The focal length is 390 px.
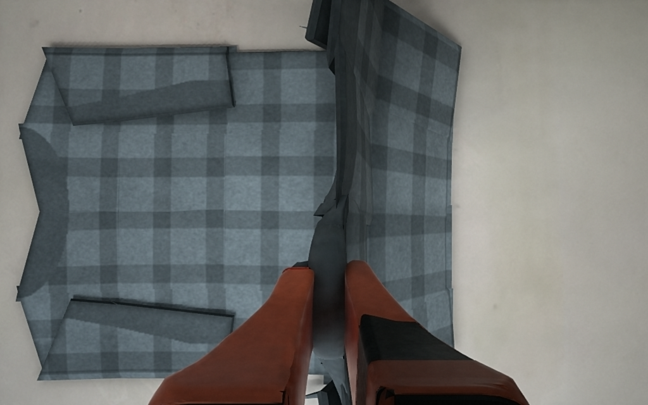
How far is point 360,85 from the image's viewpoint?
191 millimetres

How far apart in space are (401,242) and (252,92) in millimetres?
154

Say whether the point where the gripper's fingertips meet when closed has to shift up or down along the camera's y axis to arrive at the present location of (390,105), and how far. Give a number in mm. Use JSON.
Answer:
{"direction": "up", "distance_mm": 87}

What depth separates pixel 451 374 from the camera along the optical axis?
0.065m

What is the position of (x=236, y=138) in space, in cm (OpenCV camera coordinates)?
(-6.5, -4.8, 28.7)

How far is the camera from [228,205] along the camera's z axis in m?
0.286

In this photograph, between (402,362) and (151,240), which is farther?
(151,240)

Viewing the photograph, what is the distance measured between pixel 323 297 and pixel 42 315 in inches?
11.02

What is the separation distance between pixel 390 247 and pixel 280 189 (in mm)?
95

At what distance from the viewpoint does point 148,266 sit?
0.943 feet

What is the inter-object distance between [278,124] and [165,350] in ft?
0.605

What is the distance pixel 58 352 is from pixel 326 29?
295 mm

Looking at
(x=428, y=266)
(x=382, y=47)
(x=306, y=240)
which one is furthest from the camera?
(x=306, y=240)

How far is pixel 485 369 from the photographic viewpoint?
67mm

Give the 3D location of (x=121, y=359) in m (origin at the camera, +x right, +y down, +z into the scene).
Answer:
(-0.148, 0.115, 0.283)

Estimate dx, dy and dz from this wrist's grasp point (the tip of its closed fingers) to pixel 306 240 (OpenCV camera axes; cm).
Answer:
(-1.4, -0.1, 15.1)

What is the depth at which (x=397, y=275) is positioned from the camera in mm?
238

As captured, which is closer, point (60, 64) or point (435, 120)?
point (435, 120)

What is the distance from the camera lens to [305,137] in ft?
0.931

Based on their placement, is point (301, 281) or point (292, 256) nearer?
point (301, 281)

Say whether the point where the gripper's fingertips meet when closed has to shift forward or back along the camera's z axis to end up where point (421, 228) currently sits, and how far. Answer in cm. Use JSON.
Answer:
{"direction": "forward", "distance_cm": 12.5}

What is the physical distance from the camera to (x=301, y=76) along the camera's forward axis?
28.5 centimetres

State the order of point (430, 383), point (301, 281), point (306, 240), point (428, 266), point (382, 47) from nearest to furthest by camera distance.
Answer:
point (430, 383) → point (301, 281) → point (382, 47) → point (428, 266) → point (306, 240)

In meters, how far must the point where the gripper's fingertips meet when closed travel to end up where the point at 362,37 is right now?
0.124

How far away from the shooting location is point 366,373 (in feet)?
0.249

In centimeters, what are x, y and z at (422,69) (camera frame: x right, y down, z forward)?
(6.4, -8.7, 25.2)

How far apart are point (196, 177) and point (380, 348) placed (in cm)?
24.0
